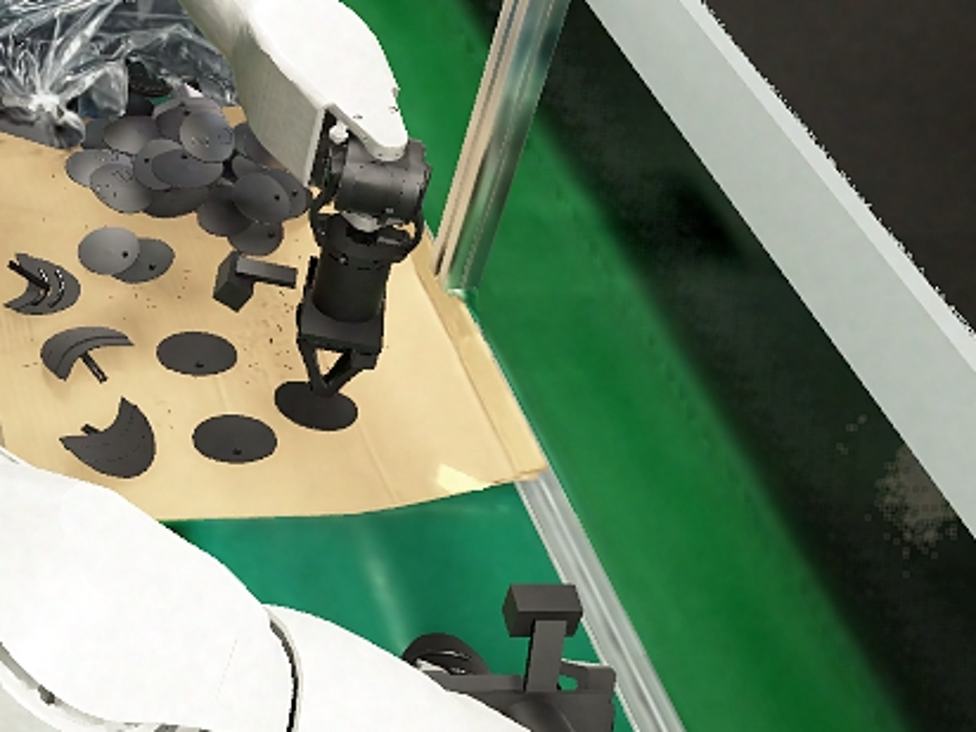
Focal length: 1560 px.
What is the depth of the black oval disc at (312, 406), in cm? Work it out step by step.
Real size ≈ 7.0 cm
Opposite edges: (275, 393), (353, 421)
Size in pixels = √((353 - 275)² + (421 - 393)²) = 83 px
Distance = focal length × real size / size in pixels = 1560 × 7.0 / 83 = 131.6 cm
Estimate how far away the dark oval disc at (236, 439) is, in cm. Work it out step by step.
Real size ≈ 7.2 cm
Opposite edges: (191, 439), (276, 439)
Size in pixels = 276 - 191 = 85 px
Distance = focal length × real size / size in pixels = 1560 × 7.2 / 85 = 132.1 cm
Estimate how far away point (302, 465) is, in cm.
130.9
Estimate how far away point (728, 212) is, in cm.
170.3
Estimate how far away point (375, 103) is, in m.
1.153
